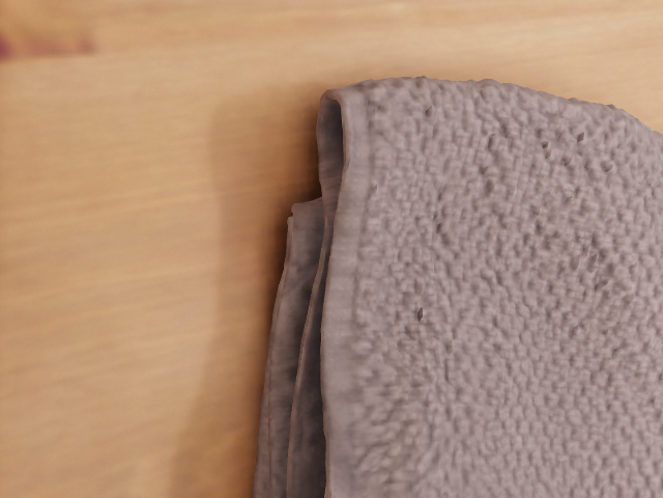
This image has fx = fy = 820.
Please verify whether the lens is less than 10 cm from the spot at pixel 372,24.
no
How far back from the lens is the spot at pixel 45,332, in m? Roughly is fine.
0.18 m
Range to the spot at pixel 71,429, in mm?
184 mm
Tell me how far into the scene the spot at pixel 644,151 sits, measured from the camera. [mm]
225 mm
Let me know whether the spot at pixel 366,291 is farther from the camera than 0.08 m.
yes
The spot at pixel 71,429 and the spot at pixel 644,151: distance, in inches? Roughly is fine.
6 in
